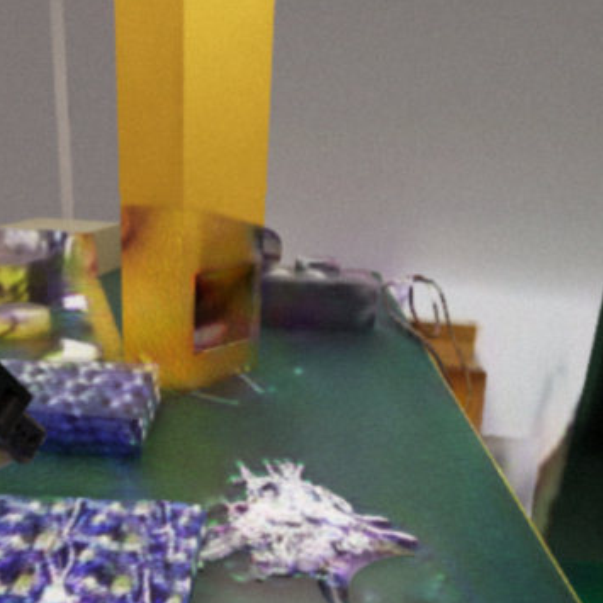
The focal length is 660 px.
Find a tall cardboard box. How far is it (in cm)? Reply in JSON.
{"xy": [189, 82], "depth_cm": 59.2}
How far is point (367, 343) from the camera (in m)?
0.868
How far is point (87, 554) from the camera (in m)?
0.396
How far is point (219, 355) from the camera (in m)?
0.713
